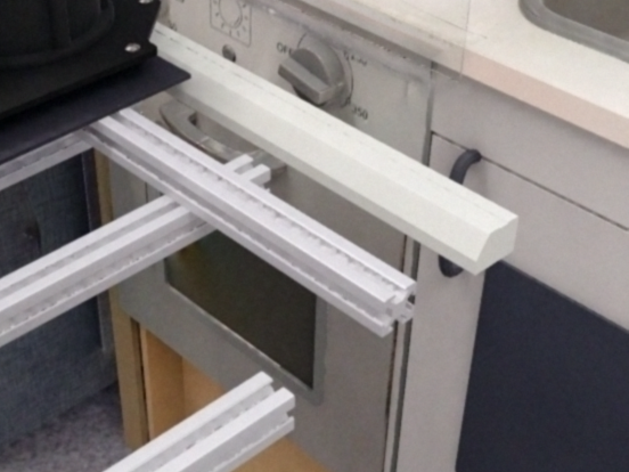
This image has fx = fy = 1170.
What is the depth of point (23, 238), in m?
1.16
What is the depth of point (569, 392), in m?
0.71
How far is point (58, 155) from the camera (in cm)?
63.7
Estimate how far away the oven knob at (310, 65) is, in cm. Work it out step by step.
True span: about 4.2 cm
Edge pixels: (295, 49), (338, 97)
Apparent span = sqrt((338 - 295)^2 + (97 - 49)^2) = 64 px
Depth = focal length * true span / apparent span = 1170 * 4.2 / 64 = 76.8 cm
